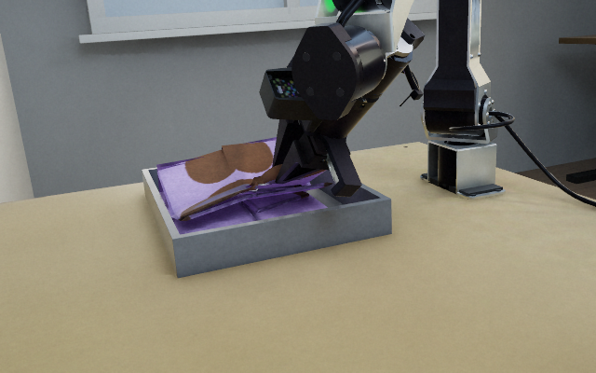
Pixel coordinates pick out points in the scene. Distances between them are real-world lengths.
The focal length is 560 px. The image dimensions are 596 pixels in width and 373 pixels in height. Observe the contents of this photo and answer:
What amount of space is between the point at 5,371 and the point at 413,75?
0.422 metres

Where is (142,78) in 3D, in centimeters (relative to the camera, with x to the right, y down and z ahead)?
(-63.7, -44.2, 228.3)

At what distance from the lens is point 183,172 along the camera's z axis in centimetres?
68.5

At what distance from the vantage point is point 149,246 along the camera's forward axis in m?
0.594

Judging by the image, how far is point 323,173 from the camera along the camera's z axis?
720 millimetres

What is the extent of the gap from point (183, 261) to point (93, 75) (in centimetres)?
191.2

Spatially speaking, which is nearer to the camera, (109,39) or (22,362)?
(22,362)

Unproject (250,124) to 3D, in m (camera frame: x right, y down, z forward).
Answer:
(-0.211, -0.278, 2.497)

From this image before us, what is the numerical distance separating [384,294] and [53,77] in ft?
6.728

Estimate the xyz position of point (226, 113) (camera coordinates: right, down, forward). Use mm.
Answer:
(-313, -321, 2444)

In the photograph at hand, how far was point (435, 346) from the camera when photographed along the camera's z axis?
38.4cm

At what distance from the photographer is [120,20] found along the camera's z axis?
2153 millimetres

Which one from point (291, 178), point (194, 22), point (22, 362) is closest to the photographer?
point (22, 362)

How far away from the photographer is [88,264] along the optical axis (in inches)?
21.97

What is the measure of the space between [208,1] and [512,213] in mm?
1944

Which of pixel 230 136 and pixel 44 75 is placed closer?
pixel 44 75

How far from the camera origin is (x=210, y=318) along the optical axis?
1.443 ft

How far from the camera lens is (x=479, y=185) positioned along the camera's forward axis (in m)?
0.701

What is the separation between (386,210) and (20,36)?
197.9cm

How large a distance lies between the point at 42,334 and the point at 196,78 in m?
2.025

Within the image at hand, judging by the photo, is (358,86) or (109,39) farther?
(109,39)

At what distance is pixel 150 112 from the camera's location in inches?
91.59

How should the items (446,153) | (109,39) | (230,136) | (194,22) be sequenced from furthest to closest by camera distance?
(230,136), (194,22), (109,39), (446,153)
